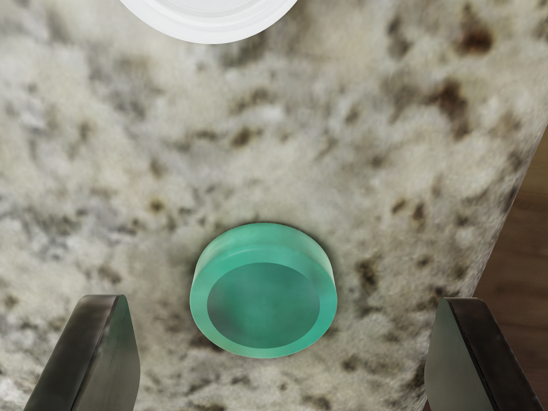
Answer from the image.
In this picture, how far from the camera is the spot at (99, 221)?
Answer: Around 105 millimeters.
In this picture, how far from the camera is the spot at (349, 370)?
Answer: Around 128 millimeters.
In this picture, how far from the camera is the spot at (391, 186)?
Answer: Around 101 millimeters.
